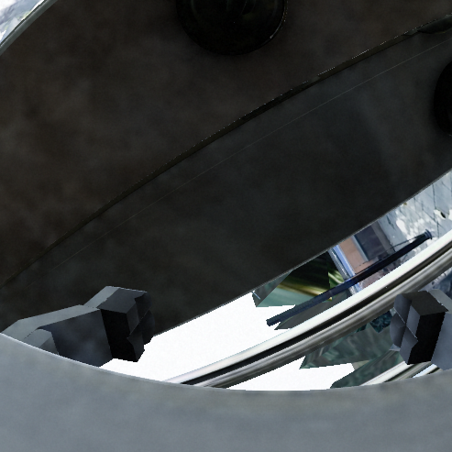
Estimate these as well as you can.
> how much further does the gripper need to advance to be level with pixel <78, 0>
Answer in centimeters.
4.9 centimeters more.
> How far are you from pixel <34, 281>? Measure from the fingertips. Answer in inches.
Close to 9.1 inches.
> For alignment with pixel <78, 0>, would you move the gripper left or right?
Left for pixel <78, 0>.
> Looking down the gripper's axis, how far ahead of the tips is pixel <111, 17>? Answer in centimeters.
About 5.8 centimeters.
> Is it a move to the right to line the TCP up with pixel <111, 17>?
nope
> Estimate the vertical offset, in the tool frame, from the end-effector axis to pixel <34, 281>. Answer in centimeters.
It's 5.4 centimeters down.
